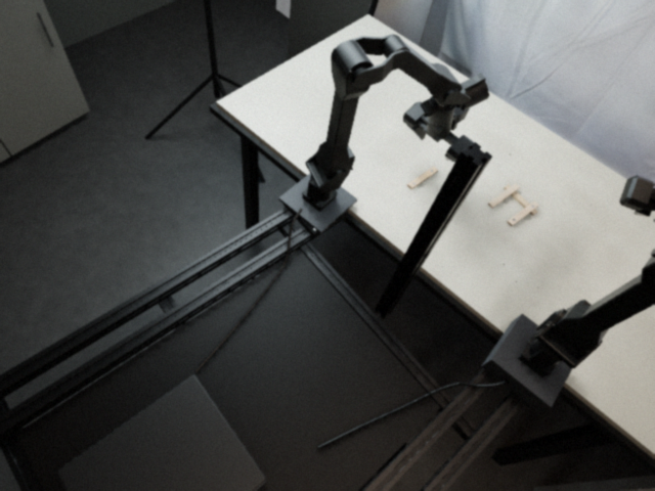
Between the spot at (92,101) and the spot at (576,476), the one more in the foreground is the spot at (576,476).
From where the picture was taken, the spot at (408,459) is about 2.8 feet away.
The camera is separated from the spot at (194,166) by 6.9 feet.
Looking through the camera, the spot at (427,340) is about 5.9 feet away.
